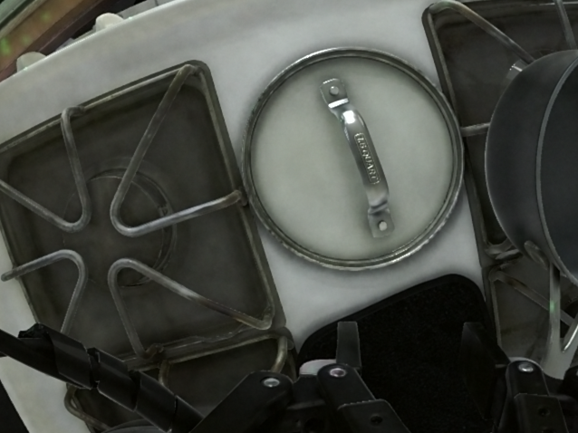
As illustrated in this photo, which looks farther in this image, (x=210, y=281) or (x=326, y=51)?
(x=210, y=281)

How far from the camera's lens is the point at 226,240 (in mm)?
350

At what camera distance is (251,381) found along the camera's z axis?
0.110m

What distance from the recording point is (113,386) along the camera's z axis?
0.350 ft

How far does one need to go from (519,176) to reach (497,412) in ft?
0.518

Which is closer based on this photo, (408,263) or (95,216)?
(95,216)

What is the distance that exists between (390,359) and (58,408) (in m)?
0.321

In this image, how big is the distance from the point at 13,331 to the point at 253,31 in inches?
13.32

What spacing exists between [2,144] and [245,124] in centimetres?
21.8

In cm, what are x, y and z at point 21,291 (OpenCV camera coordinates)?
(-24.4, 6.1, 33.4)

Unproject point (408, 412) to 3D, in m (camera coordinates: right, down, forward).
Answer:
(0.105, 0.172, 0.340)

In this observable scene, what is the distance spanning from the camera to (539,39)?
12.84 inches

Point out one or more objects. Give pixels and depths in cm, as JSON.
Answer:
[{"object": "glass lid", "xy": [374, 164], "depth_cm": 27.1}]

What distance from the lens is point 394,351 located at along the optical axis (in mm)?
330

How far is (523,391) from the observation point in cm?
9.6

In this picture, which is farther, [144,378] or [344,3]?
[344,3]

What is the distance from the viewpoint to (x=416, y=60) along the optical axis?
0.312 meters

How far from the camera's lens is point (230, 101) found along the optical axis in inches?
12.43
